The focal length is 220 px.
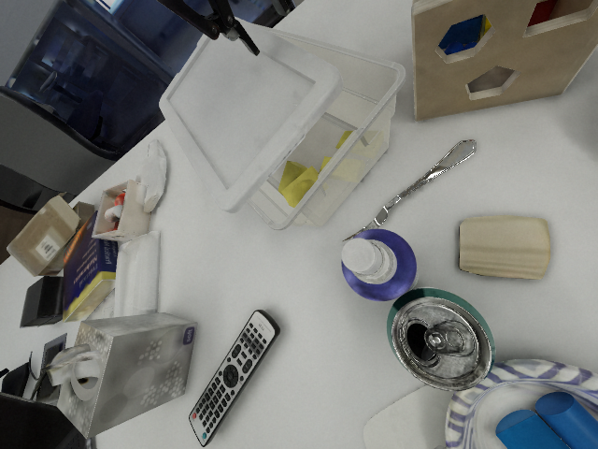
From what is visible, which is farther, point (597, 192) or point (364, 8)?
point (364, 8)

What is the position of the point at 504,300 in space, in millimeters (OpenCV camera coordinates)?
(203, 76, 219)

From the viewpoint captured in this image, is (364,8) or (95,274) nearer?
(364,8)

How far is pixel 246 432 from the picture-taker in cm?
31.2

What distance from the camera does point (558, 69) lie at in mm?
211

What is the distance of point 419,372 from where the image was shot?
143mm

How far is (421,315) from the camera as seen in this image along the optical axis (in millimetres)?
150

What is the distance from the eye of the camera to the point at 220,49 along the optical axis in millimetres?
359

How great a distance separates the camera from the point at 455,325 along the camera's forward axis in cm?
14.1

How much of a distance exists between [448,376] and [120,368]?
0.384m

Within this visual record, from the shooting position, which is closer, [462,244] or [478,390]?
[478,390]

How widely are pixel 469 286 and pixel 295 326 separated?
21.7 cm

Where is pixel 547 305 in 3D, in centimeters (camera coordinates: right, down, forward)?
(23.0, 7.5, 20.5)

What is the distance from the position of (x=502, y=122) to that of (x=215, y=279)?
0.473 m

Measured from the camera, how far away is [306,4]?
0.473 meters

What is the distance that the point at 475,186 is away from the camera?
0.253m

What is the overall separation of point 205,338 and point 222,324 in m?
0.047

